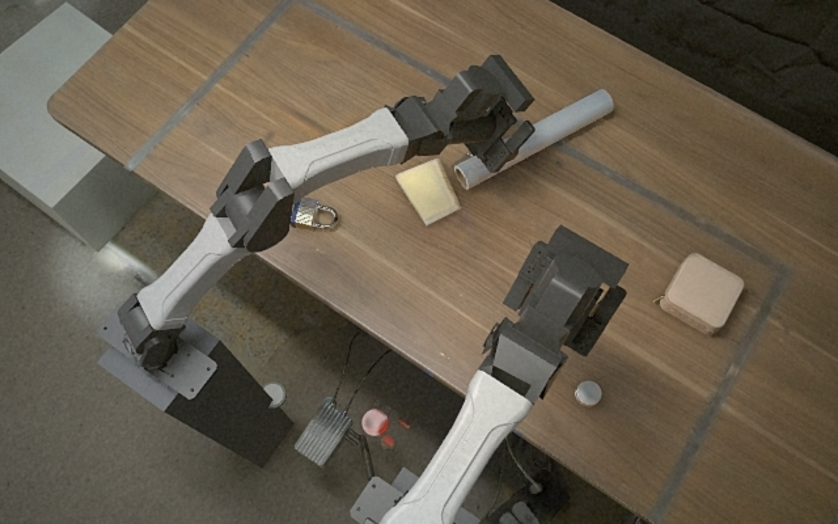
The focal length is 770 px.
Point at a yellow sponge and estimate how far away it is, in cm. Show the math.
Pixel: (418, 182)
Opposite edges: (416, 166), (440, 218)
Span in the image = √((440 − 416)² + (218 − 166)²) = 57 px
Actual span ≈ 10.5 cm
Distance from the camera = focal length × actual span / span in the image = 770 × 10.5 / 57 = 141.8 cm
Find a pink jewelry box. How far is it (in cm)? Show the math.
Pixel: (707, 284)
Opposite edges: (673, 276), (731, 311)
Span in the image = √((731 − 673)² + (311 − 276)²) = 68 px
Actual span ≈ 10.4 cm
Distance from the camera = focal length × actual span / span in the image = 770 × 10.4 / 68 = 117.8 cm
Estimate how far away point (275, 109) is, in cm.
140.5
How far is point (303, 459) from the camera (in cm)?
203.5
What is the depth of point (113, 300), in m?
2.18
